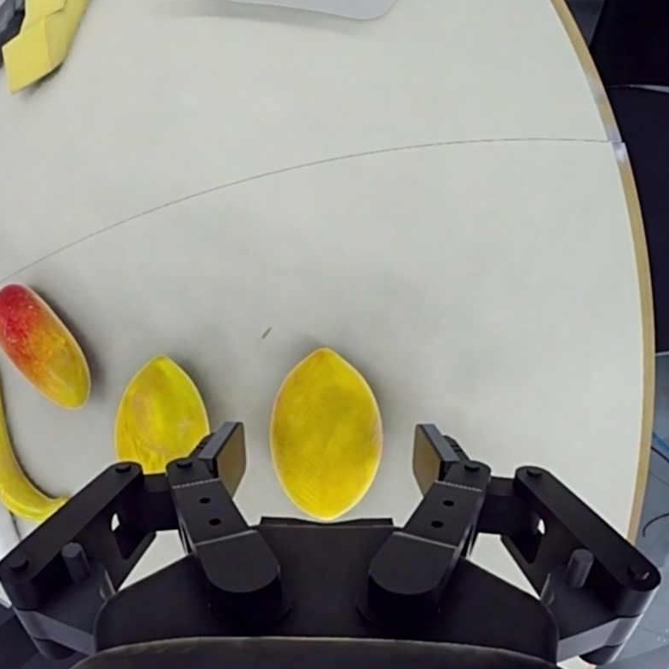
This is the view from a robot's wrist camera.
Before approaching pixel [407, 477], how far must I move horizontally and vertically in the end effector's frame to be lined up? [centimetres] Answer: Right 3.9 cm, down 3.4 cm
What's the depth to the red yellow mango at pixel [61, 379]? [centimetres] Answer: 18.6 cm
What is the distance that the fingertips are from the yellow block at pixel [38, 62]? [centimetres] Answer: 38.7 cm
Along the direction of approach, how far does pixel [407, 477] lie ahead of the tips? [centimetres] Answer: 3.3 cm
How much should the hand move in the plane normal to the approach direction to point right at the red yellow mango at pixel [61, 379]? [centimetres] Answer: Left 16.0 cm, up 1.7 cm
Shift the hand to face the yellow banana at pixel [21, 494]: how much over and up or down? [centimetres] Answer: Left 26.4 cm, down 9.1 cm
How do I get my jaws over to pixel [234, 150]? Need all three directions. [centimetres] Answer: Left 5.2 cm, up 14.0 cm, forward 6.4 cm
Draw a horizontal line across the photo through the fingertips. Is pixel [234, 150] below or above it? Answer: Above
